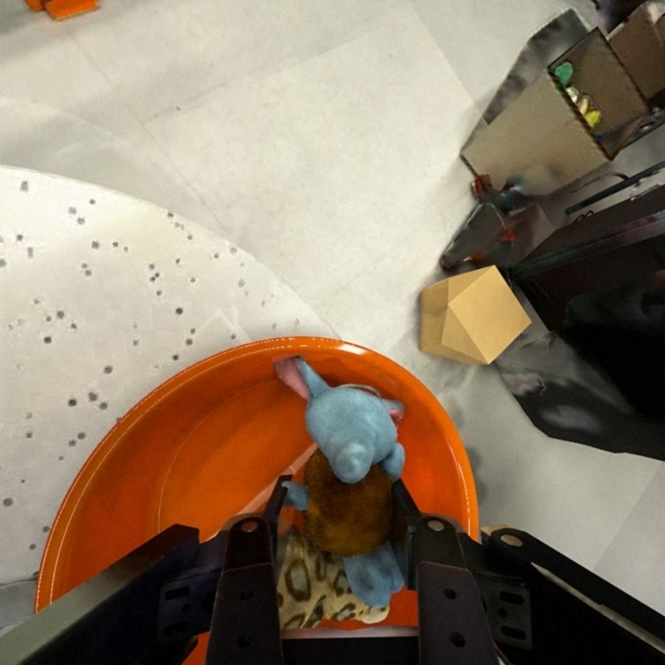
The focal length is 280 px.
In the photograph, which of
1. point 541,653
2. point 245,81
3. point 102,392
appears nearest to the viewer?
point 541,653

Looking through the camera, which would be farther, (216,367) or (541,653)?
(216,367)

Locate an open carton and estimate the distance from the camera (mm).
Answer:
(520,138), 761 mm

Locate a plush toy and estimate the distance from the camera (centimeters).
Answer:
(351, 492), 10.5 centimeters

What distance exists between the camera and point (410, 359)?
2.622 ft

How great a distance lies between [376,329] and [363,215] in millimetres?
333

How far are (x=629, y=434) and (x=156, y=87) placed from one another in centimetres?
138.9

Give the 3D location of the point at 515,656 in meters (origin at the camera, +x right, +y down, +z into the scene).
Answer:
(0.045, 0.079, 0.067)

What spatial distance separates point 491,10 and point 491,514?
173.0 centimetres

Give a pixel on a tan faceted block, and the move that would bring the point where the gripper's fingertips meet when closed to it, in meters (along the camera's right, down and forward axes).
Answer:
(473,334), offset (0.330, -0.070, 0.526)

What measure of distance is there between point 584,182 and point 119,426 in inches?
60.21

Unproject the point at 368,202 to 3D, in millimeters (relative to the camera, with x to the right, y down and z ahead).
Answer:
(106, -382, 810)

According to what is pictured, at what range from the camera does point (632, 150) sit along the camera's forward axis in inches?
44.79

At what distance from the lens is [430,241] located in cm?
85.2

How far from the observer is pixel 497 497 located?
32.68 inches

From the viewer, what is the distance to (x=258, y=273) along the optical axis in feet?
0.497

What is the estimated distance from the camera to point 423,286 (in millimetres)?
832

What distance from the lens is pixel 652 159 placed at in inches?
45.90

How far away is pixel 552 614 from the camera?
0.206 feet

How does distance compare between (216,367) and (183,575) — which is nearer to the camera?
(183,575)
